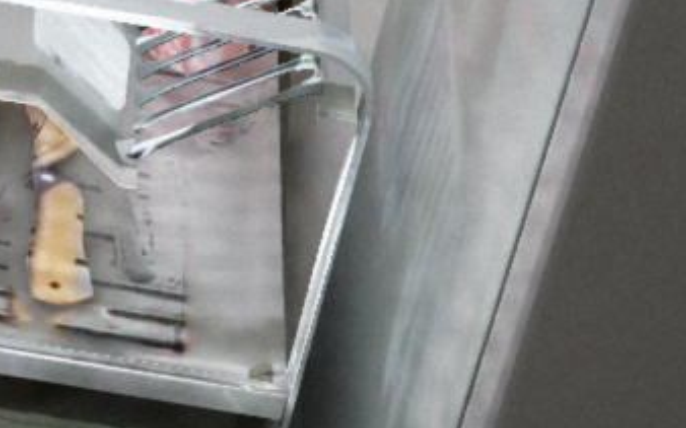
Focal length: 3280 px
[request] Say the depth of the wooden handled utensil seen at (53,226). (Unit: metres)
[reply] About 2.06 metres from the camera.
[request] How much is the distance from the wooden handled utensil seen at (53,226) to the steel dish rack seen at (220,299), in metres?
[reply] Just about 0.12 metres.
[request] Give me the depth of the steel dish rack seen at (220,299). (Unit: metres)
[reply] The camera is 2.05 metres from the steel dish rack seen at (220,299).
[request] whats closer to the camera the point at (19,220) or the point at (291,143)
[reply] The point at (19,220) is nearer.
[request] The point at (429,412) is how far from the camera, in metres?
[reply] The point at (429,412) sits about 1.90 metres away.
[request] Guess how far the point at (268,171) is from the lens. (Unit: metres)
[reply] The camera is 2.16 metres from the point at (268,171).
